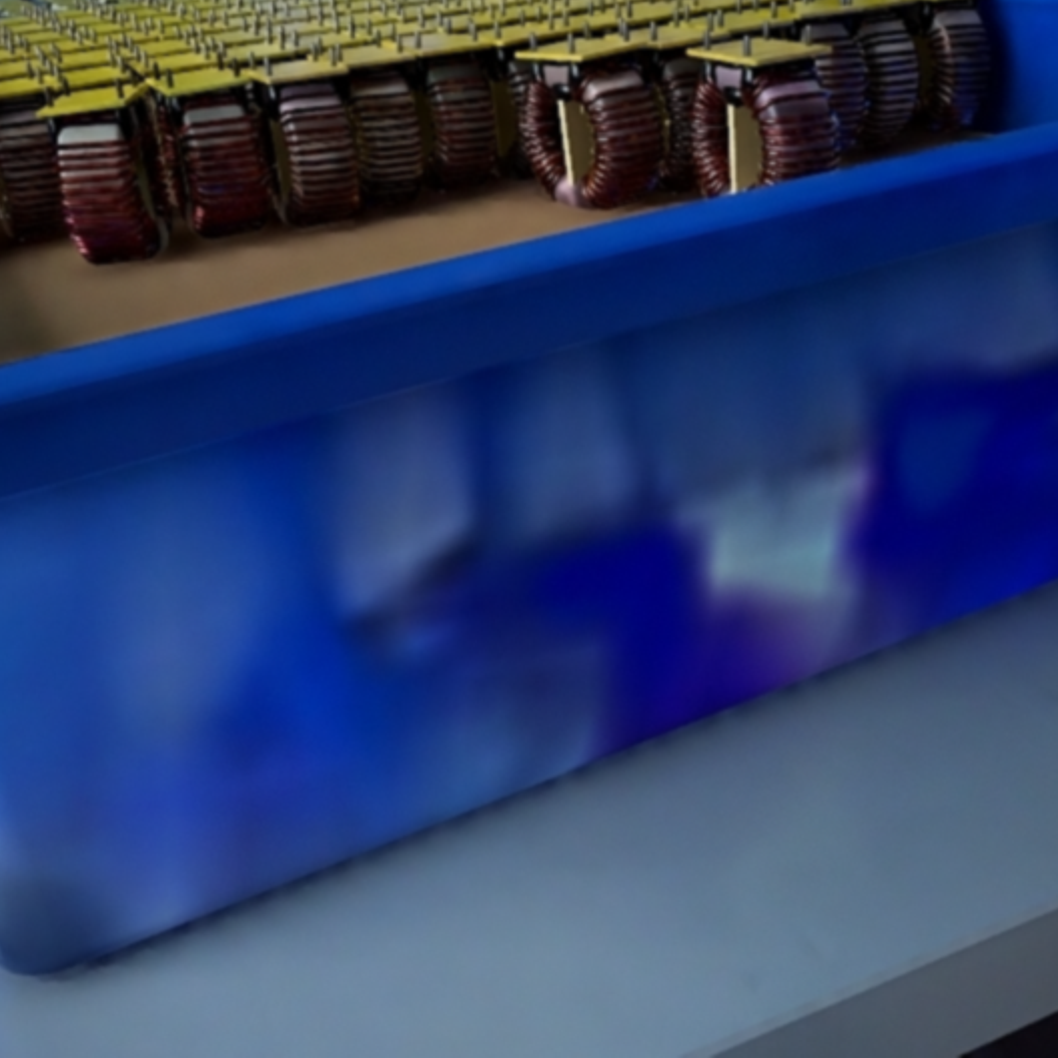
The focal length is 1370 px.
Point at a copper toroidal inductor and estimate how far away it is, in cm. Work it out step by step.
Position in the image: (203, 105)
Endpoints: (197, 70), (230, 236)
Span in pixels = sqrt((230 - 197)**2 + (236 - 70)**2) = 169 px
Real span ~ 3.8 cm
Depth = focal length * real span / span in pixels = 1370 * 3.8 / 169 = 30.8 cm
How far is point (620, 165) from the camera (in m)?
0.286
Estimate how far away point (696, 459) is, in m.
0.178
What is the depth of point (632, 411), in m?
0.171
